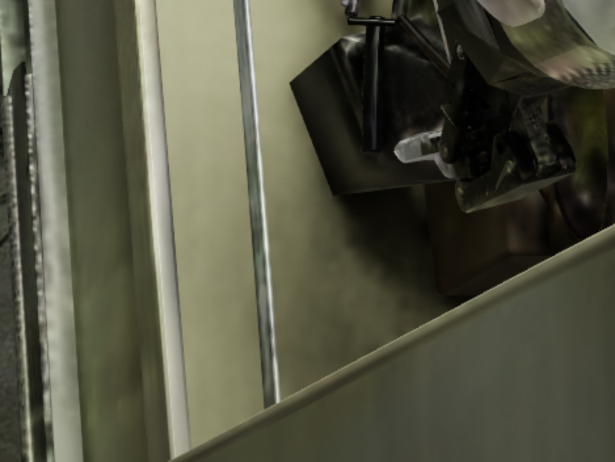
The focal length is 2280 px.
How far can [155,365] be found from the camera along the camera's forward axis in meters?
0.909

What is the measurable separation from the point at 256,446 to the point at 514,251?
0.346 m

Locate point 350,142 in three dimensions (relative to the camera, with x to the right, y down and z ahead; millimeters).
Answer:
(21, -43, 1099)

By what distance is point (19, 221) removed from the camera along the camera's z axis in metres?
1.069

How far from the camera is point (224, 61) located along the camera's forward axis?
1127mm

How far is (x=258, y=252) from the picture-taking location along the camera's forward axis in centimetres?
86.3

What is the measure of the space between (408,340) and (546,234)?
44.2 centimetres

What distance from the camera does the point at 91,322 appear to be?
100.6cm

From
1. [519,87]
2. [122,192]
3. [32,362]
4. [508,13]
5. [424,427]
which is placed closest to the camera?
[424,427]

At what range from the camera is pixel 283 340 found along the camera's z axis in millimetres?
1099

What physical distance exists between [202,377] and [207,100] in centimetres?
13.9

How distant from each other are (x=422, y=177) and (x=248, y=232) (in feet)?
0.299

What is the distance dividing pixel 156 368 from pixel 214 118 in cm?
23.6

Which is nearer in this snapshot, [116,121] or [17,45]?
[116,121]

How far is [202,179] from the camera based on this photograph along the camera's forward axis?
110.5 centimetres

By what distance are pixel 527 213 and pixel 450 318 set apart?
1.515ft

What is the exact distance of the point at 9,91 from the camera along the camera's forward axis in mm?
1087

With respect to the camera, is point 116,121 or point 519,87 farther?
point 116,121

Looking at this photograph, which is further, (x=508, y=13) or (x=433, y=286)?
(x=433, y=286)

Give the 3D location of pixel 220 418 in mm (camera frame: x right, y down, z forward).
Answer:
(-41, 88, 1076)

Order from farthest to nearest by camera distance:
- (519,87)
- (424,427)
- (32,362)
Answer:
(32,362) > (519,87) > (424,427)

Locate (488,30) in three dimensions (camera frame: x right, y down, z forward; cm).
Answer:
(6.8, -7.5, 85.5)

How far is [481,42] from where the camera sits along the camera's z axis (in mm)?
863
